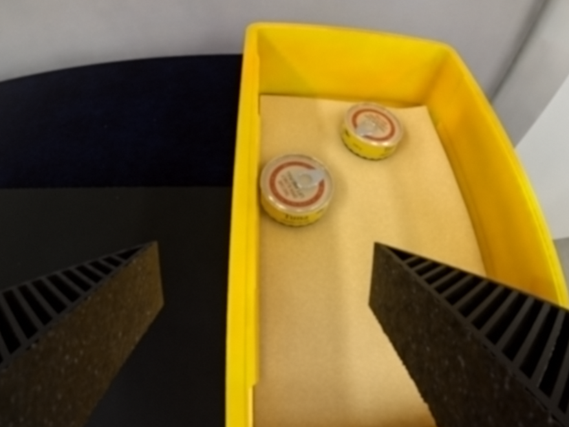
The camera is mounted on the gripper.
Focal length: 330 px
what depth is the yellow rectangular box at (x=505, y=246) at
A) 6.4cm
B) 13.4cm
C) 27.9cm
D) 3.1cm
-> C
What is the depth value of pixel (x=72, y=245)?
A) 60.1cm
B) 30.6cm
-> B
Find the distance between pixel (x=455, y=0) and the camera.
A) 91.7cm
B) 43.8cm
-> B
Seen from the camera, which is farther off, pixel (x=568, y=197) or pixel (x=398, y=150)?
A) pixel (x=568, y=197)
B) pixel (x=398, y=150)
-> A
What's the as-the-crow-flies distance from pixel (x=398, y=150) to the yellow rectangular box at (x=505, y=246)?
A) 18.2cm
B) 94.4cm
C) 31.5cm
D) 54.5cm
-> A
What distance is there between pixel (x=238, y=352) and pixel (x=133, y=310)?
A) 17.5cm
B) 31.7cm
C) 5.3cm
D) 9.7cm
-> D
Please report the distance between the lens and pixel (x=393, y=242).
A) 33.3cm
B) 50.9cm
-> A
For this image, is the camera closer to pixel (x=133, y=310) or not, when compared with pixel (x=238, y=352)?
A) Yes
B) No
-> A
